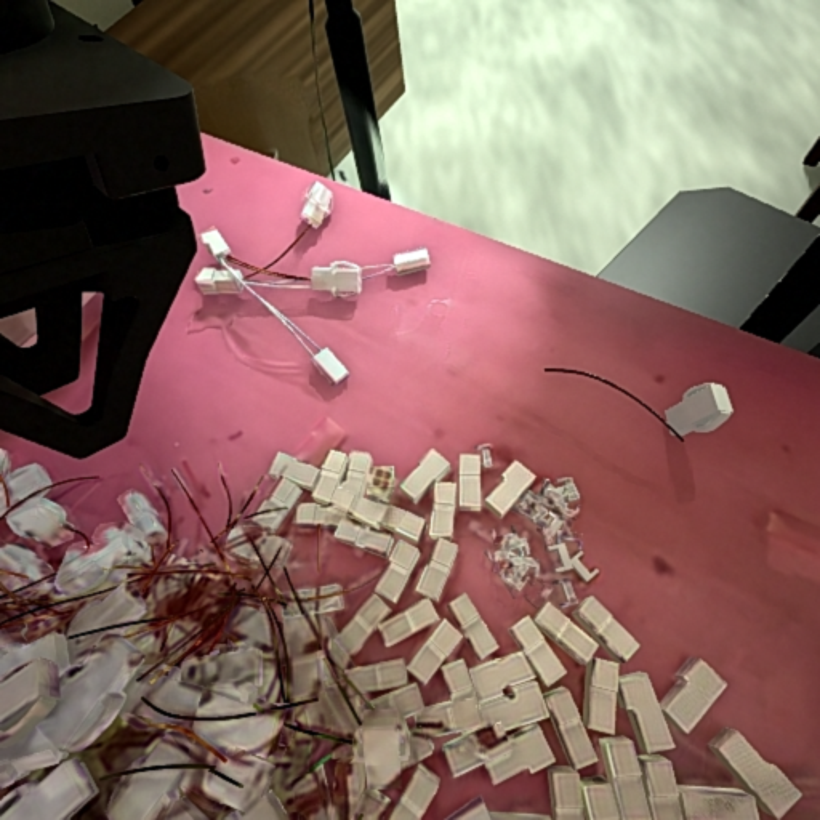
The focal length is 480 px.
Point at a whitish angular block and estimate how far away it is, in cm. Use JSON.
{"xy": [90, 695], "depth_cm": 14.8}
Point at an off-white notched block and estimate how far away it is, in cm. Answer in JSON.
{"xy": [683, 700], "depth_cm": 18.0}
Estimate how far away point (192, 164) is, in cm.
8.3
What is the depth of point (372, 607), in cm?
20.4
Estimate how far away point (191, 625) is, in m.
0.199
